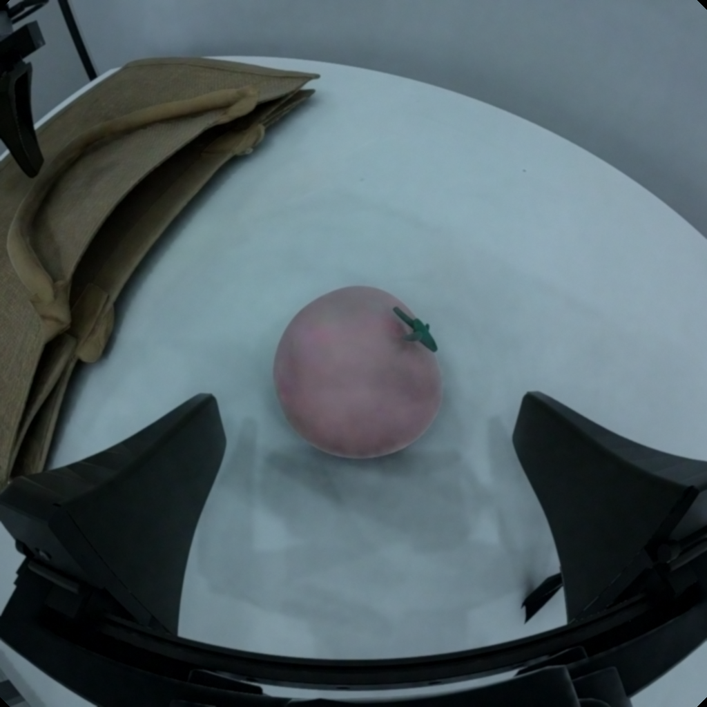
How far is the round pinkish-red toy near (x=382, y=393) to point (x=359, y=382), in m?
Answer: 0.007 m.
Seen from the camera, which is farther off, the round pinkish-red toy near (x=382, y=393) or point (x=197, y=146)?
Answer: Point (x=197, y=146).
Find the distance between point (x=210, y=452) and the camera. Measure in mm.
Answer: 96 mm.
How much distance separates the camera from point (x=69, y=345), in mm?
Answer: 133 mm.
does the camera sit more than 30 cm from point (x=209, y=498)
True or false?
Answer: False.
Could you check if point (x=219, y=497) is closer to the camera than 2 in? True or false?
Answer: False.
